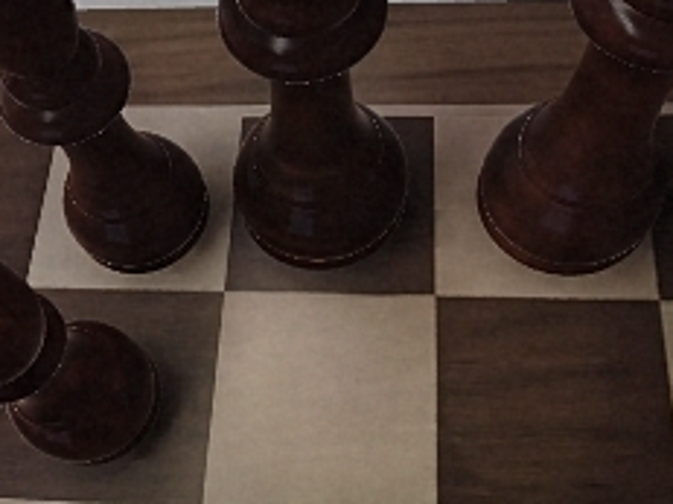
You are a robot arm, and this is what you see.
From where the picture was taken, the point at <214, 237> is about 0.14 meters away.
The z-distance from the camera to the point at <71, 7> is 0.09 meters.
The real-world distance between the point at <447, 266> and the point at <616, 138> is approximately 0.04 meters.
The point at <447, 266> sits 0.13 meters from the camera.
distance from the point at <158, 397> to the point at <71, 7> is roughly 0.06 meters
